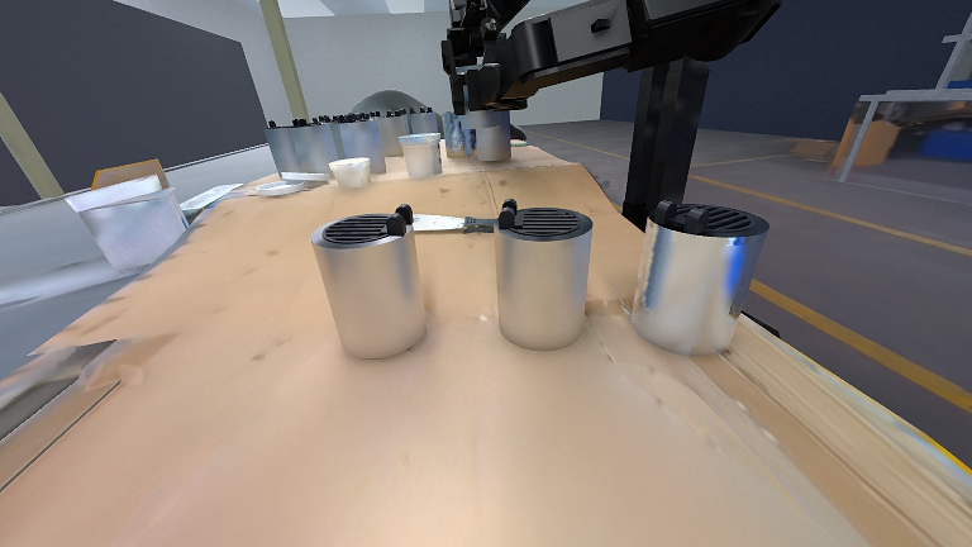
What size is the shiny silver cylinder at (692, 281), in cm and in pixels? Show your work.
Physical size ≈ 13.1 cm
Endpoints: (675, 353), (712, 205)
Apparent size = √((712 − 675)² + (353 − 205)²) = 153 px
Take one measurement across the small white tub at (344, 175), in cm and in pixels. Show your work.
Physical size ≈ 6.8 cm
Endpoints: (333, 173), (370, 173)
Apparent size = 370 − 333 = 37 px
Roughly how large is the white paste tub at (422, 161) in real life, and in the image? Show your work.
Physical size ≈ 7.3 cm
Endpoints: (403, 156), (440, 154)
Apparent size = √((440 − 403)² + (156 − 154)²) = 37 px
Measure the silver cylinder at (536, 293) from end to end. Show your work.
Physical size ≈ 13.0 cm
Endpoints: (531, 350), (545, 207)
Apparent size = √((545 − 531)² + (350 − 207)²) = 144 px
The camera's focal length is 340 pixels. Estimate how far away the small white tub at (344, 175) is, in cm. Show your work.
Depth = focal length × physical size ÷ apparent size = 340 × 6.8 ÷ 37 = 62.5 cm
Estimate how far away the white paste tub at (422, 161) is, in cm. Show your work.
Depth = focal length × physical size ÷ apparent size = 340 × 7.3 ÷ 37 = 67.1 cm
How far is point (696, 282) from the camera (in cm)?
25.8
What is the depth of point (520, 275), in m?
0.275
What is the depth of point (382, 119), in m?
0.970
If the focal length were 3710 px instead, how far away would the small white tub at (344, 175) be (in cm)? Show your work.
Depth = focal length × physical size ÷ apparent size = 3710 × 6.8 ÷ 37 = 681.8 cm
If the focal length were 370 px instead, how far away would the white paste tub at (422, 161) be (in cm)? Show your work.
Depth = focal length × physical size ÷ apparent size = 370 × 7.3 ÷ 37 = 73.0 cm
